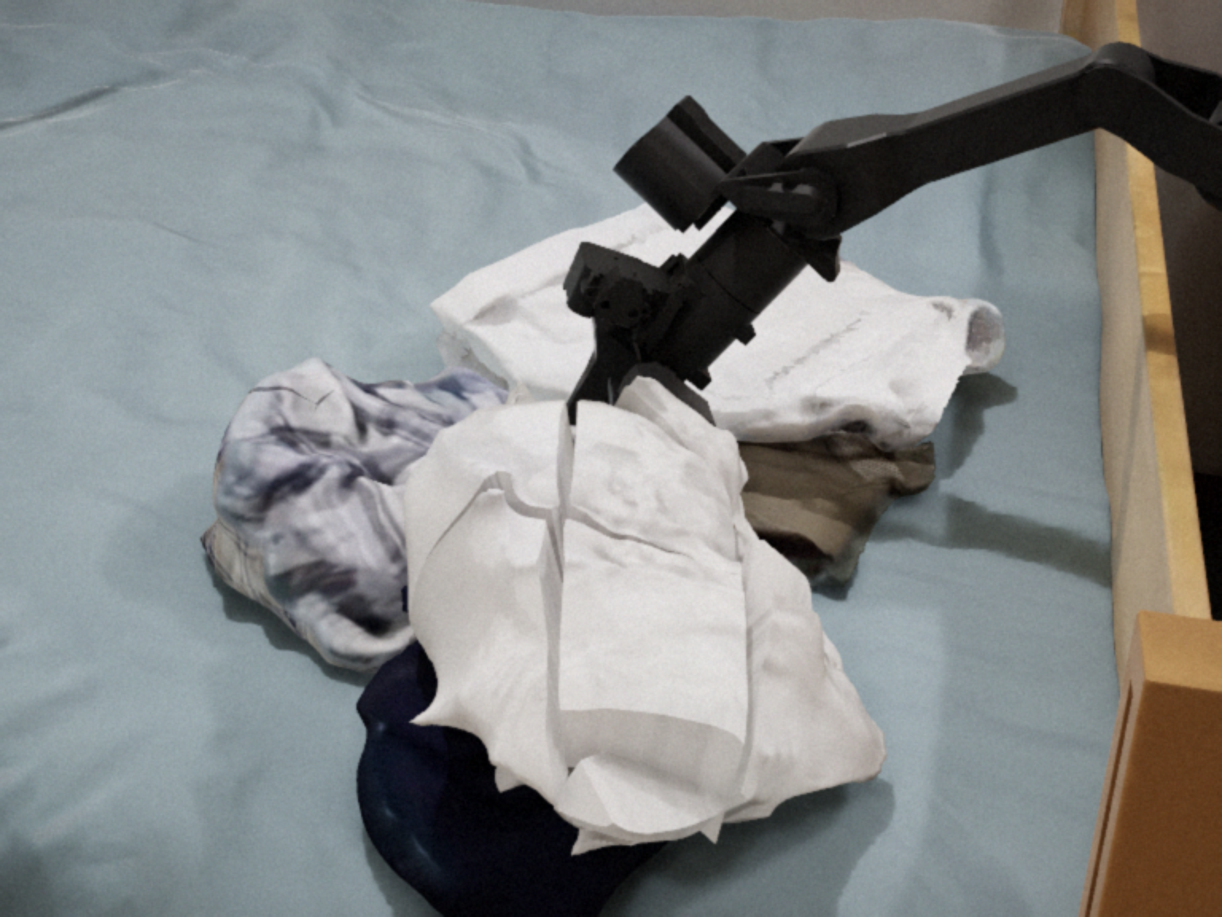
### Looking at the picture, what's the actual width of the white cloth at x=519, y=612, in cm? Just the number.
21.2

